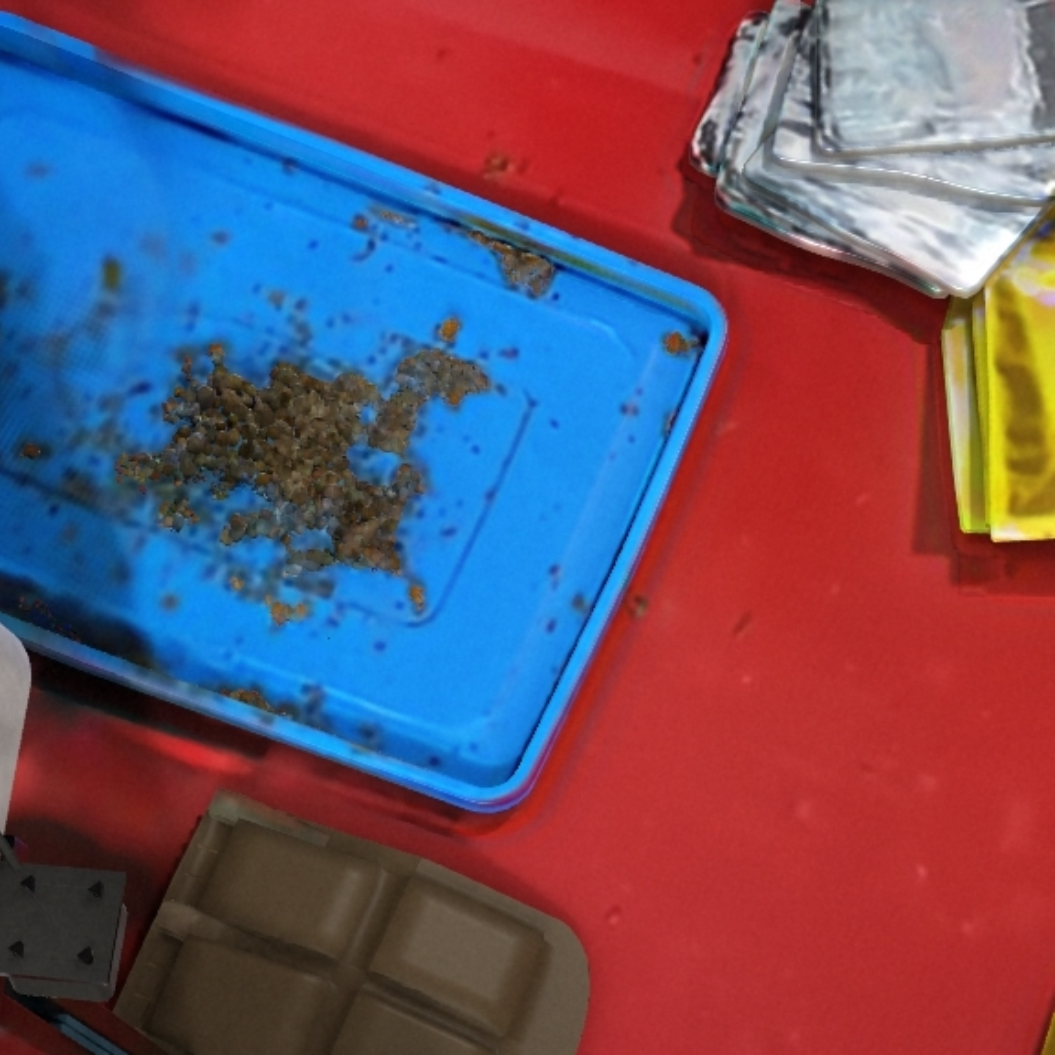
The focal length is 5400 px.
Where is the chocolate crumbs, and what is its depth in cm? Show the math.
Pixel: (317, 438)
Edges: (310, 498), (317, 415)
Apparent span = sqrt((317 - 310)^2 + (498 - 415)^2) = 83 px
Physical span ≈ 2.2 cm
Distance from the camera = focal length * physical span / apparent span = 5400 * 2.2 / 83 = 143.1 cm
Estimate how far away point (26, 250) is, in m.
1.443
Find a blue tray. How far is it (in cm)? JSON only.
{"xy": [63, 162], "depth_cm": 145.4}
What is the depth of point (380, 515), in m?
1.408
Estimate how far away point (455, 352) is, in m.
1.431
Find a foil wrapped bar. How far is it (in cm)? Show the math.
Pixel: (957, 251)
Edges: (740, 178), (1010, 252)
Apparent span = sqrt((1010 - 740)^2 + (252 - 178)^2) = 280 px
Physical span ≈ 7.4 cm
Distance from the camera = focal length * physical span / apparent span = 5400 * 7.4 / 280 = 142.7 cm
